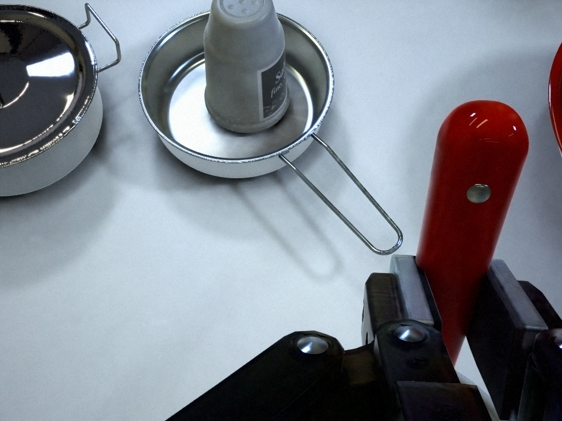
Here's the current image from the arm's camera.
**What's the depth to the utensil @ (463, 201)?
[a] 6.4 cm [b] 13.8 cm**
b

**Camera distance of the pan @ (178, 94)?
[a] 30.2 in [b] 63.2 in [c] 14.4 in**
c

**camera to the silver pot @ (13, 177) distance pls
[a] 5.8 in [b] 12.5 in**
b

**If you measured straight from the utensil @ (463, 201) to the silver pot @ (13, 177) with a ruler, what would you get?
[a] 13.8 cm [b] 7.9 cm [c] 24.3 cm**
c

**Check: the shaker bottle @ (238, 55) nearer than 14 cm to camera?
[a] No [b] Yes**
a

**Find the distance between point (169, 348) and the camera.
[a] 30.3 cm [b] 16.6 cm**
a

